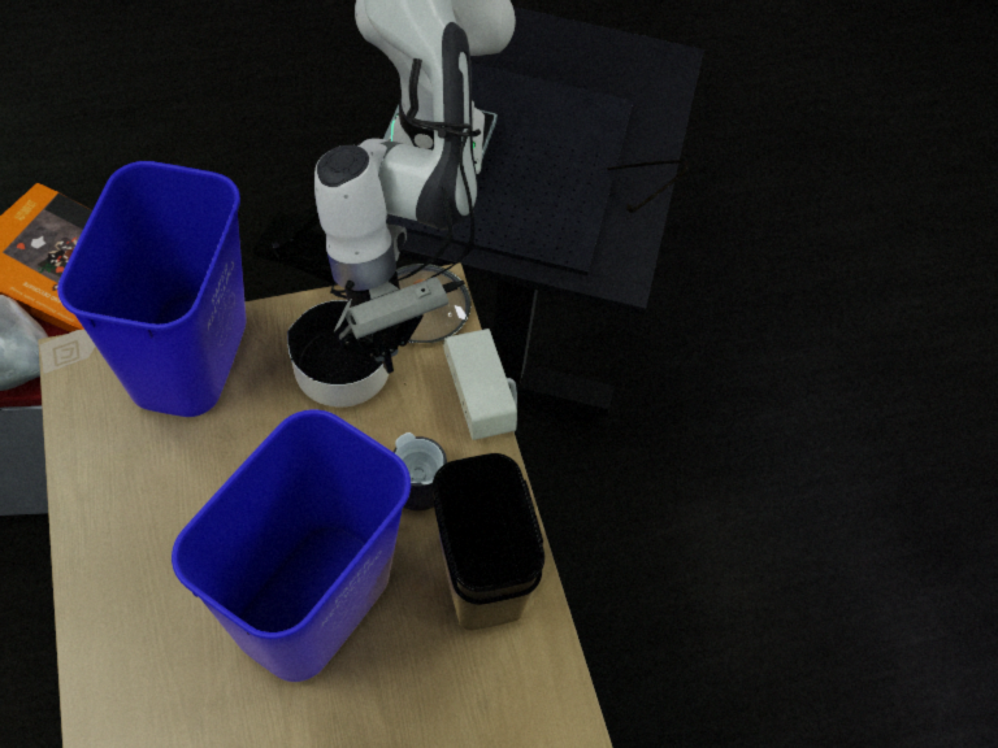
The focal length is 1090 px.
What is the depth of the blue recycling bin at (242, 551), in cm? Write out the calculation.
Physical span ~ 30.4 cm
Edges: (226, 631), (379, 444)
Span in the image = sqrt((379 - 226)**2 + (631 - 444)**2) = 242 px
Distance = focal length * physical span / span in the image = 1090 * 30.4 / 242 = 136.9 cm
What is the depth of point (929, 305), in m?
2.90
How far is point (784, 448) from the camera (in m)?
2.64
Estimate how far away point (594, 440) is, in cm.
261.4
